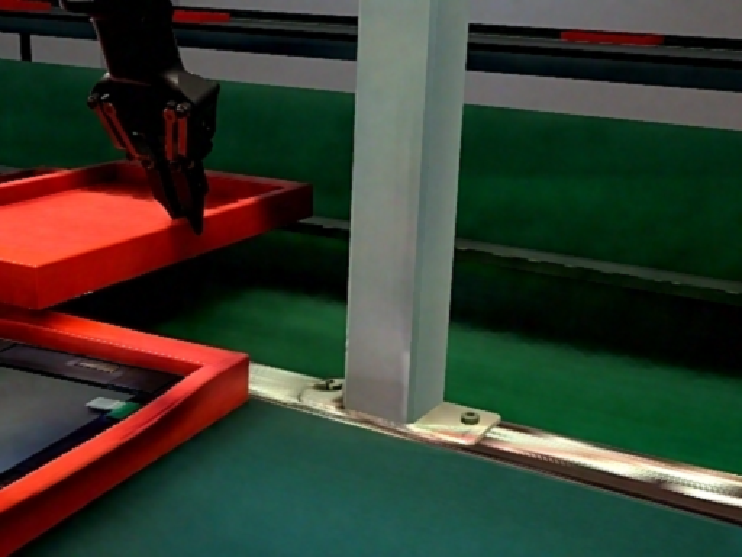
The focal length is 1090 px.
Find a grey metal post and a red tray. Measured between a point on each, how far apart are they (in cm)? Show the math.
Grey metal post: pixel (407, 329), depth ≈ 61.1 cm
Red tray: pixel (165, 415), depth ≈ 57.5 cm
Gap across the image ≈ 13.6 cm
Depth gap = 61.1 - 57.5 = 3.6 cm
Total distance = √(gap across the image² + depth gap²) = √(13.6² + 3.6²) = 14.1 cm
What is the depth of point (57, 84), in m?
2.202
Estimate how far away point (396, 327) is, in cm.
61.4
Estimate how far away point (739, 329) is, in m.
0.844
